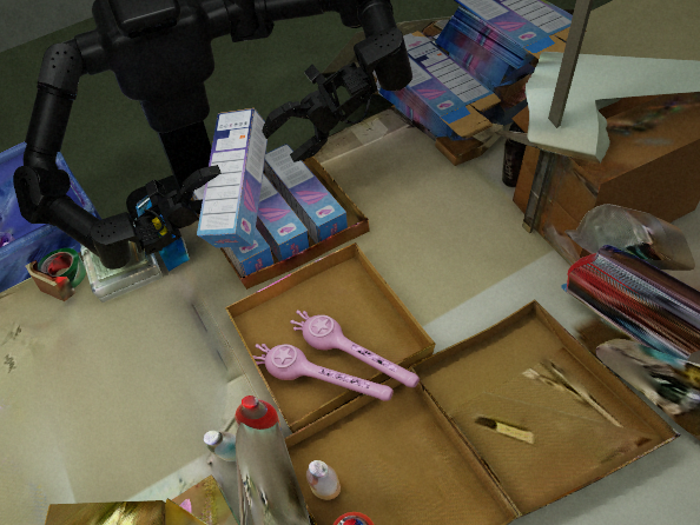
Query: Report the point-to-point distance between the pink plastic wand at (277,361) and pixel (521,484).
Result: 0.6 meters.
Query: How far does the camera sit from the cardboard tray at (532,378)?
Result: 1.3 meters.
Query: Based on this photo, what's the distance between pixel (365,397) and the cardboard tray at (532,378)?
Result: 0.4 meters.
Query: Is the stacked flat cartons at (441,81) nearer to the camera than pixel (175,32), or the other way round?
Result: Pixel (175,32).
